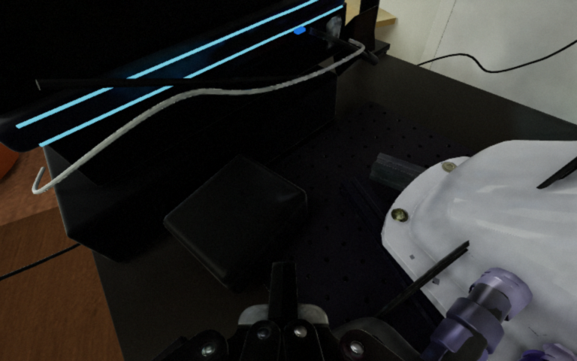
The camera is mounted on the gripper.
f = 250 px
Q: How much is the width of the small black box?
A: 11.1 cm
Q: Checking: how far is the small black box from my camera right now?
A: 23.5 cm
